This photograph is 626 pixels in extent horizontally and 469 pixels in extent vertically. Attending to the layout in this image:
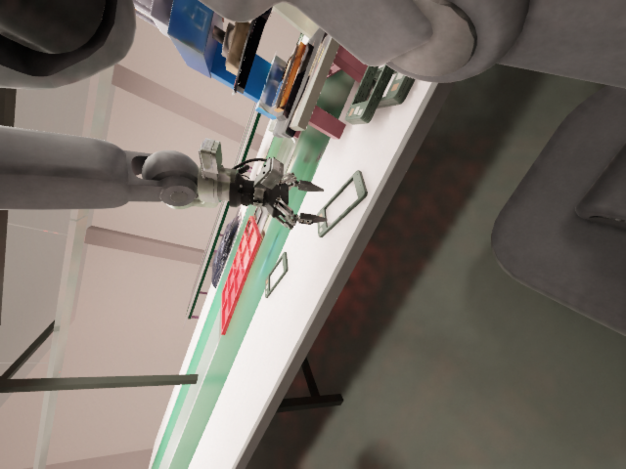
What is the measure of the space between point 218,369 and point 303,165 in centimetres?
101.7

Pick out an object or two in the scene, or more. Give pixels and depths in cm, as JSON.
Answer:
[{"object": "orange fixture", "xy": [295, 78], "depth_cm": 58.9}, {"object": "tan rectangular block", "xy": [235, 38], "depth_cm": 53.3}, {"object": "red tray", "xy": [245, 254], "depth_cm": 117.8}]

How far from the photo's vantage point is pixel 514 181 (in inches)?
33.34

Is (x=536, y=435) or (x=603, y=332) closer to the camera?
(x=603, y=332)

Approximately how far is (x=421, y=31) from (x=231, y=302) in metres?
1.243

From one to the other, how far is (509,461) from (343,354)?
0.829 metres

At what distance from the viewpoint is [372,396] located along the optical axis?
112.4cm

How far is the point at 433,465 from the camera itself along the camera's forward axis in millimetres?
819

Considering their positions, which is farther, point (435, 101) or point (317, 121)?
point (317, 121)

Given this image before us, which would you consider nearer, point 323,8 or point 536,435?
point 323,8

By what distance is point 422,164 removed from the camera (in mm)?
1256

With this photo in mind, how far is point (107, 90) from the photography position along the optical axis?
42.23 inches

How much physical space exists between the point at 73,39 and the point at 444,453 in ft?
4.412

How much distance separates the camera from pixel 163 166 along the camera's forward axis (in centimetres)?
35.2

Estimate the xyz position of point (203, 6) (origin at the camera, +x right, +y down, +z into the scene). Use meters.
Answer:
(-0.240, -0.503, 0.470)

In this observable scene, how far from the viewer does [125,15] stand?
0.581 feet

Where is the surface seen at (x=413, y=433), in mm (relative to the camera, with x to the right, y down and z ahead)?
(427, 848, 910)

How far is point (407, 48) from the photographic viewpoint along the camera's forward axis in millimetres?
222
